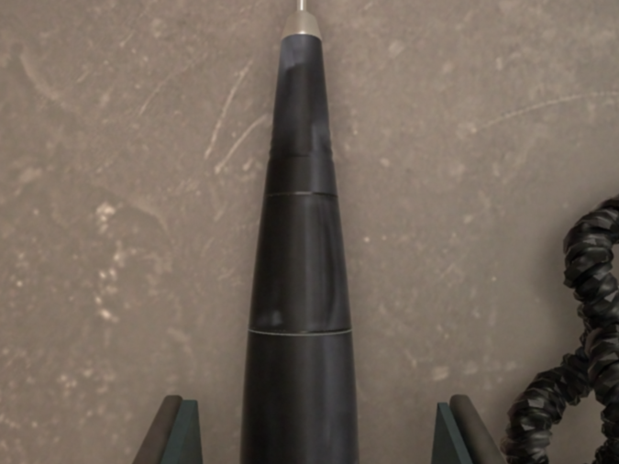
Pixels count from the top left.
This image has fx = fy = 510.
ok so the spot at (283,253) and the spot at (242,281), which one is further away from the camera in this shot Answer: the spot at (242,281)
Which one is more distant from the lens: the black rotary handpiece near (303,461) or the spot at (372,296)? Answer: the spot at (372,296)
How far from the camera would you say the spot at (358,446) is, in inches? Answer: 4.7 in
How far away from the viewer does the spot at (217,435) sit, in inches? Answer: 5.4 in
